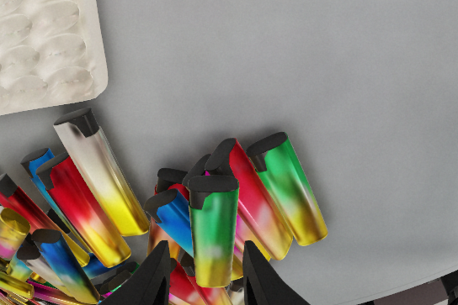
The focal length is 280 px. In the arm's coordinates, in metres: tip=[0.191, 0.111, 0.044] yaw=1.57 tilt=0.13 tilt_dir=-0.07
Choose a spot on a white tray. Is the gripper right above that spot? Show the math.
White tray: pixel (18, 22)
Where the gripper would land: (206, 232)
Error right in the picture ~ -0.079 m
Error up in the picture ~ 0.094 m
Picture right, in the arm's axes = (cos(yaw), sin(yaw)) = (cos(1.57), sin(1.57)) = (0.001, 1.000)
Picture up, in the arm's axes = (-sin(yaw), cos(yaw)) = (-1.000, 0.001)
Move = error right * picture right + error up * picture up = -0.079 * (0.001, 1.000) + 0.094 * (-1.000, 0.001) = (-0.094, -0.079) m
Target = tip + move = (0.191, 0.111) + (-0.094, -0.079) = (0.097, 0.032) m
Length of the move = sqrt((-0.094)**2 + (-0.079)**2) = 0.123 m
Lined up (within 0.02 m)? 0.123 >= 0.02, so no
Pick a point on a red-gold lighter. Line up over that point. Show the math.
Red-gold lighter: pixel (82, 215)
Where the gripper would land: (206, 232)
Error right in the picture ~ -0.067 m
Error up in the picture ~ -0.006 m (measured parallel to the ground, though from here the point appears above the landing spot)
Picture right, in the arm's axes = (cos(yaw), sin(yaw)) = (cos(1.57), sin(1.57)) = (0.001, 1.000)
Picture up, in the arm's axes = (-sin(yaw), cos(yaw)) = (-1.000, 0.001)
Move = error right * picture right + error up * picture up = -0.067 * (0.001, 1.000) + (-0.006) * (-1.000, 0.001) = (0.006, -0.067) m
Target = tip + move = (0.191, 0.111) + (0.006, -0.067) = (0.197, 0.044) m
Length of the move = sqrt(0.006**2 + (-0.067)**2) = 0.067 m
Lined up before the move (within 0.02 m)? 0.067 >= 0.02, so no
